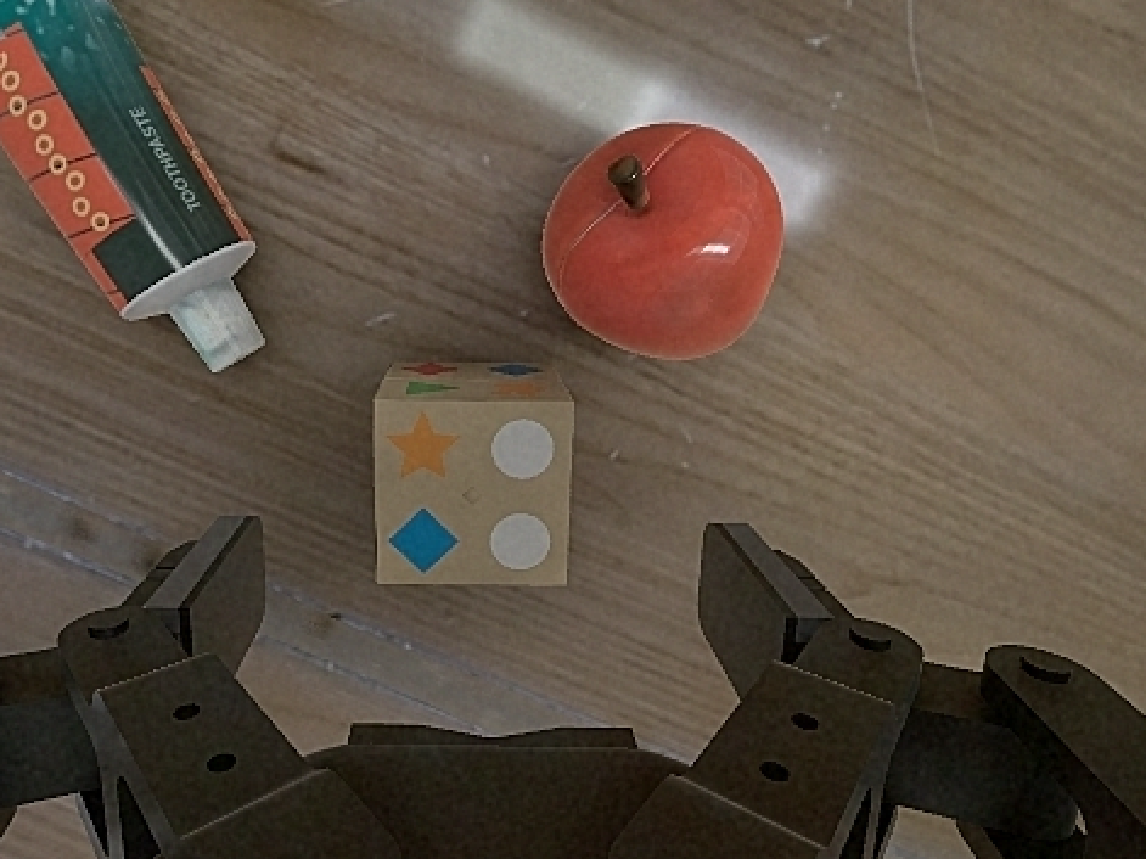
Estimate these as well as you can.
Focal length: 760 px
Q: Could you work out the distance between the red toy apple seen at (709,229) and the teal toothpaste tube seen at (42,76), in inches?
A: 6.1 inches
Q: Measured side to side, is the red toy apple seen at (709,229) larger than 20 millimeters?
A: Yes
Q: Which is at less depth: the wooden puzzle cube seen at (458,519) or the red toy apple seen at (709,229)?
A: The red toy apple
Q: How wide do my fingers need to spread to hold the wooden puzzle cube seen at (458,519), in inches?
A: 1.9 inches
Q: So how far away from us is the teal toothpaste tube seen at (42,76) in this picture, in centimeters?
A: 17.6 centimeters
